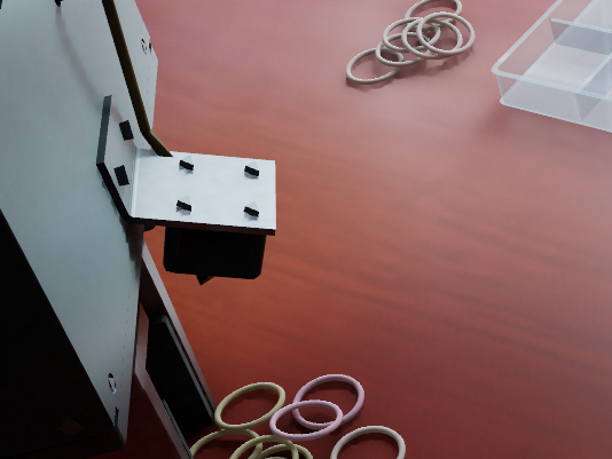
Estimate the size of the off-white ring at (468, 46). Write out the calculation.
Real span: about 2.0 cm
Edges: (416, 34), (474, 34)
Apparent span = 474 - 416 = 58 px
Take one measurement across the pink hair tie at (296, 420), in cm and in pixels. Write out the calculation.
Real span: about 2.0 cm
Edges: (270, 420), (341, 420)
Apparent span = 341 - 270 = 71 px
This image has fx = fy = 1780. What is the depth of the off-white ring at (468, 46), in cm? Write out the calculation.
Distance = focal length * real span / apparent span = 1780 * 2.0 / 58 = 61.4 cm
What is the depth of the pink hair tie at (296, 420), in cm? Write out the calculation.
Distance = focal length * real span / apparent span = 1780 * 2.0 / 71 = 50.1 cm
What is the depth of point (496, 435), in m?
0.47
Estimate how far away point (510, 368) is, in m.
0.48
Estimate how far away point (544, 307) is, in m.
0.50
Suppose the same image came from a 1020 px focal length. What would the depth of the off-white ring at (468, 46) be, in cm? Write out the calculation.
Distance = focal length * real span / apparent span = 1020 * 2.0 / 58 = 35.2 cm
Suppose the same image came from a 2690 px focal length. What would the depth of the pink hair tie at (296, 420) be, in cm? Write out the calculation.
Distance = focal length * real span / apparent span = 2690 * 2.0 / 71 = 75.8 cm
